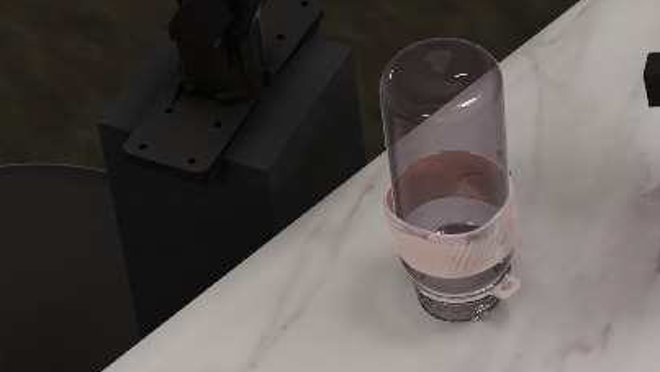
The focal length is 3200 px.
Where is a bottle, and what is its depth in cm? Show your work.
Pixel: (446, 169)
Edges: (388, 186), (510, 173)
Apparent size = sqrt((510 - 388)^2 + (186 - 173)^2) = 123 px
Real size ≈ 8.1 cm
Distance from the camera = focal length * real size / apparent size = 3200 * 8.1 / 123 = 210.7 cm
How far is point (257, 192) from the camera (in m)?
2.316
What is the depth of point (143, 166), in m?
2.302
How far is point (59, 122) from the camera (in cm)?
337.0
